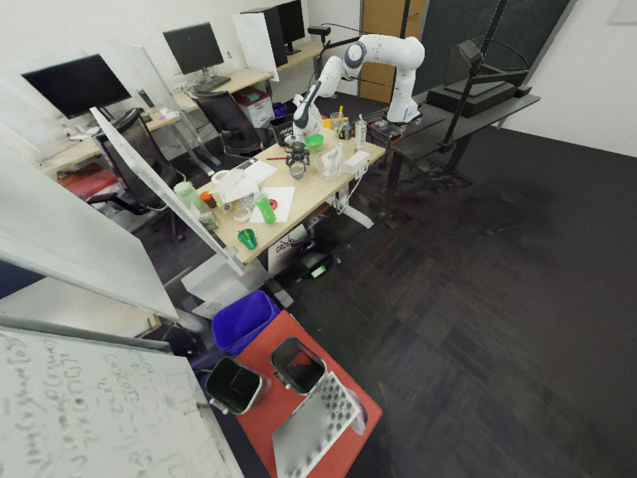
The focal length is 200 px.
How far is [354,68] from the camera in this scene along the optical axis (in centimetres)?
106.4

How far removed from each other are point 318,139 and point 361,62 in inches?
19.78

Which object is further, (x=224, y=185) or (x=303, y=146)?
(x=303, y=146)

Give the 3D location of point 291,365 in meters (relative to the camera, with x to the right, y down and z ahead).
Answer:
(-0.113, 0.529, 0.826)

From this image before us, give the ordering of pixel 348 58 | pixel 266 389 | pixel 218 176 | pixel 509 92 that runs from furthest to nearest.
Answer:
pixel 509 92, pixel 218 176, pixel 348 58, pixel 266 389

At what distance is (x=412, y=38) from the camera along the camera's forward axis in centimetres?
106.9

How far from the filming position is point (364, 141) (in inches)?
48.68

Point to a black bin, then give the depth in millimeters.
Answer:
(249,385), 795 millimeters

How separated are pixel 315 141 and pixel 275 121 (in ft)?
1.054

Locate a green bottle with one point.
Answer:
(270,218)

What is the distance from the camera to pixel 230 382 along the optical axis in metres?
0.799

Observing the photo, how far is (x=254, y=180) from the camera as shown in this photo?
1.297 m

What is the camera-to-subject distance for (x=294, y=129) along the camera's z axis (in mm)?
1221

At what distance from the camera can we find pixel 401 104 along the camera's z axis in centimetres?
125.7

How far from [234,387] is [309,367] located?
0.312m

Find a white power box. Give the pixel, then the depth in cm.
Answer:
[349, 168], 119.1 cm

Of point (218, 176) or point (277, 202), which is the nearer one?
point (277, 202)

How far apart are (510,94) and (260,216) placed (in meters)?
1.951

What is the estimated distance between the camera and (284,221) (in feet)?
3.459

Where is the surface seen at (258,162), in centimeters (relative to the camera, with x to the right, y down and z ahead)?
(-43.2, -55.1, 141.9)
